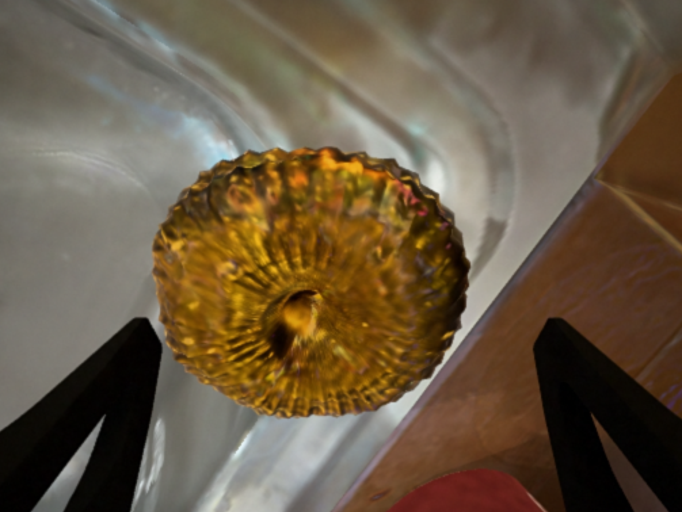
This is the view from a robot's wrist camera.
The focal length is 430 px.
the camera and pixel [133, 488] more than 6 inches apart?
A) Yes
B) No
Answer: B
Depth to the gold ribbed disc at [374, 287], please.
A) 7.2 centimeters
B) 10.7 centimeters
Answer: B
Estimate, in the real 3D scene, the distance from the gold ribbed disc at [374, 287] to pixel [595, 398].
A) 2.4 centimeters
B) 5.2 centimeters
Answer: B
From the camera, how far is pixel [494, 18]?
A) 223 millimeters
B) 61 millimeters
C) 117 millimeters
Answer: C
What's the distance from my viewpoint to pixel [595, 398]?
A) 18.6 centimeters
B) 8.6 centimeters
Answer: B
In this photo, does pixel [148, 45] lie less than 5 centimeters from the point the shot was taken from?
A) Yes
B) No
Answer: B
